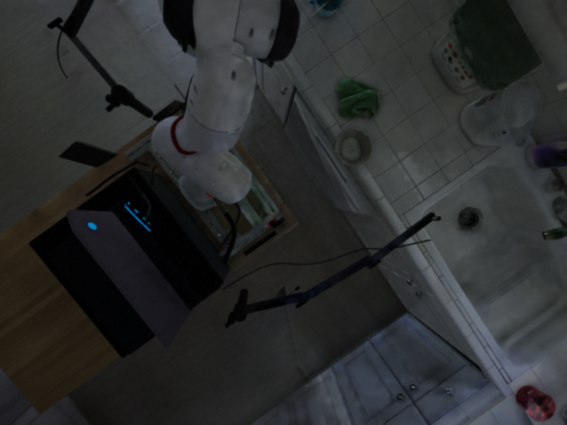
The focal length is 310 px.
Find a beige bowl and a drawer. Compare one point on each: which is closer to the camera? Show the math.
Beige bowl: pixel (351, 147), depth ≈ 109.1 cm
Drawer: pixel (466, 381), depth ≈ 133.5 cm
Depths: 109.1 < 133.5
Closer to the camera: beige bowl
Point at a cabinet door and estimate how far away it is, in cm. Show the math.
Location: (382, 398)
Edge pixels: (345, 404), (391, 371)
Apparent span = √((391 − 345)² + (404 − 371)²) = 57 px
Actual span ≈ 29.7 cm
Depth = focal length × actual span / apparent span = 310 × 29.7 / 57 = 161.5 cm
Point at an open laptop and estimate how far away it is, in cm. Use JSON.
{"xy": [105, 277], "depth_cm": 87.3}
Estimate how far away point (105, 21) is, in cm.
189.0
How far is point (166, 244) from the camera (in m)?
0.91
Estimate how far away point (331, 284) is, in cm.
93.6
